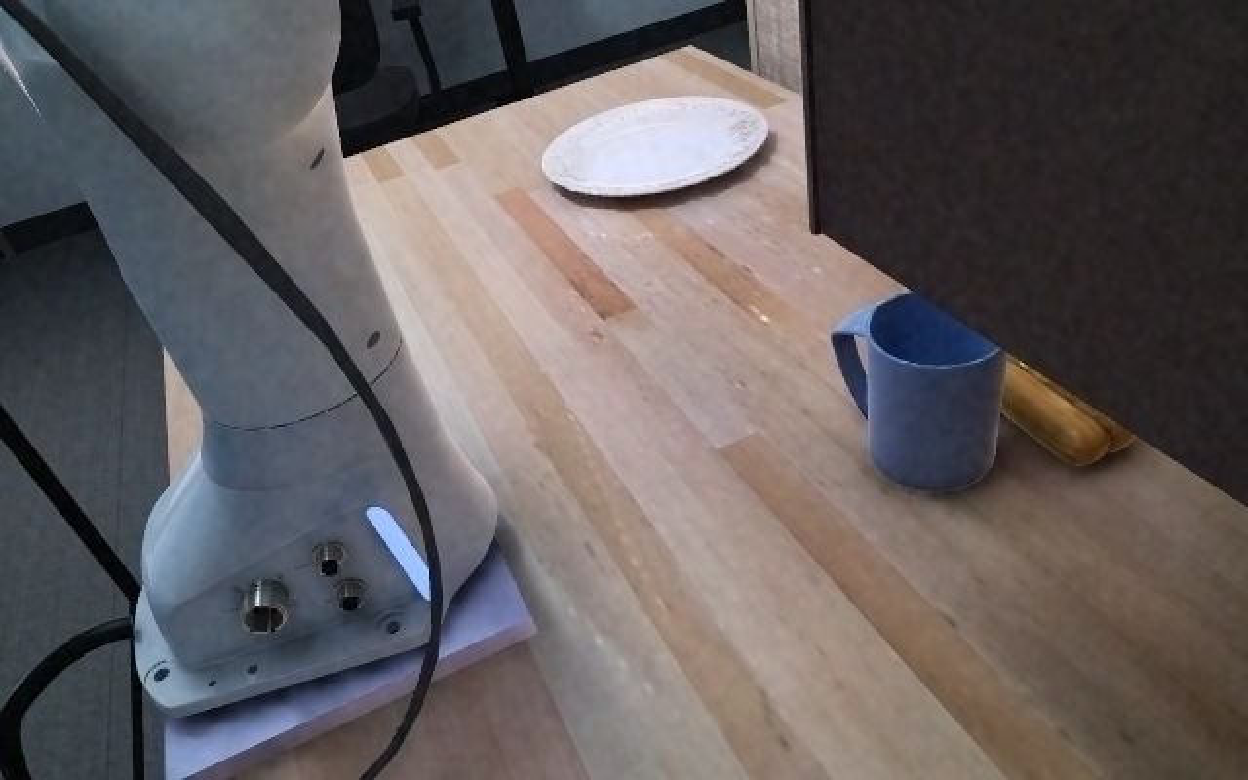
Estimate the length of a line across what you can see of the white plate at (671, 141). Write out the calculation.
True span ≈ 25.5 cm
Edges: (542, 169), (768, 123)
Apparent span = sqrt((768 - 542)^2 + (169 - 123)^2) = 231 px
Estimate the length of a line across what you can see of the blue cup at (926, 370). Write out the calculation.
True span ≈ 12.3 cm
Edges: (900, 294), (966, 485)
Apparent span = sqrt((966 - 900)^2 + (485 - 294)^2) = 202 px
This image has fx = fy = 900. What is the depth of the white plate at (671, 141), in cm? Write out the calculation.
Distance from the camera = focal length * true span / apparent span = 900 * 25.5 / 231 = 99.4 cm
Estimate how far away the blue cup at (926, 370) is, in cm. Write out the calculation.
Distance from the camera = focal length * true span / apparent span = 900 * 12.3 / 202 = 54.8 cm
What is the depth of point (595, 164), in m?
1.021
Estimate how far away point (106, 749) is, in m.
1.460
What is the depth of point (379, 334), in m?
0.456
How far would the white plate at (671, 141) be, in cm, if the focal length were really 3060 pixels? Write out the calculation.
Distance from the camera = focal length * true span / apparent span = 3060 * 25.5 / 231 = 337.8 cm
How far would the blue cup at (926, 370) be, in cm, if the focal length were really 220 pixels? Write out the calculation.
Distance from the camera = focal length * true span / apparent span = 220 * 12.3 / 202 = 13.4 cm
